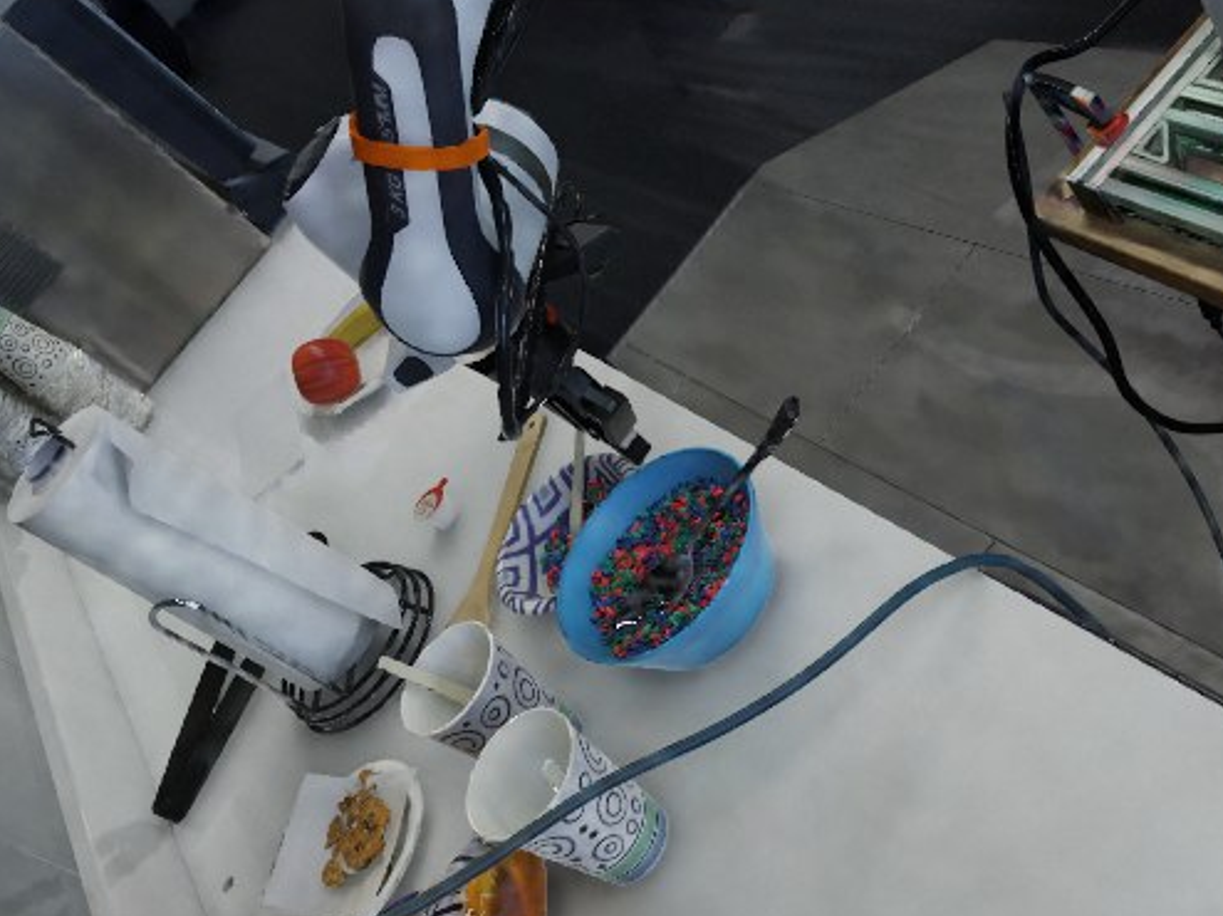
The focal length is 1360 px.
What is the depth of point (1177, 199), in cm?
102.3
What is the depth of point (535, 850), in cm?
83.4
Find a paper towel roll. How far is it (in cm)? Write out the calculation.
Pixel: (105, 503)
Edges: (36, 453), (363, 652)
Size in the image = √((363 − 36)² + (652 − 453)²) = 383 px
Real size ≈ 29.8 cm
Distance = focal length × real size / size in the image = 1360 × 29.8 / 383 = 105.8 cm
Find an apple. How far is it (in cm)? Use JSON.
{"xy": [320, 380], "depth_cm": 150.3}
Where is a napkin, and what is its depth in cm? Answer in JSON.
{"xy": [283, 894], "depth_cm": 105.3}
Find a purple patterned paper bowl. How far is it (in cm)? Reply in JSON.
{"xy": [538, 518], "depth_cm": 114.8}
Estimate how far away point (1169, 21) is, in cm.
246.5
